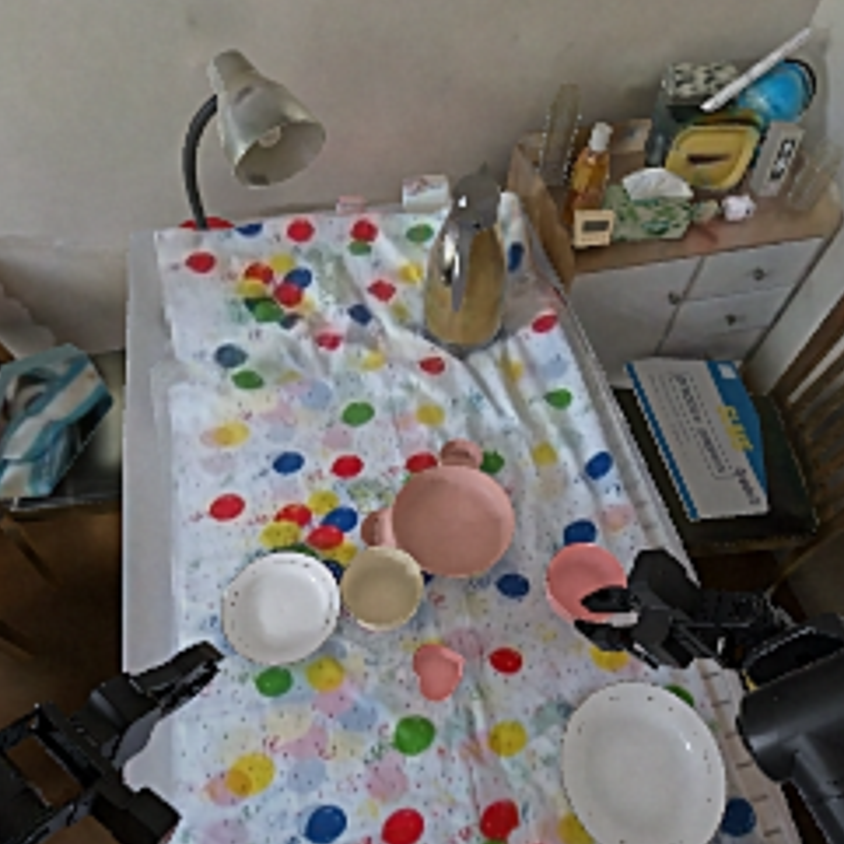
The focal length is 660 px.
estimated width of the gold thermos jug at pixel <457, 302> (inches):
5.1
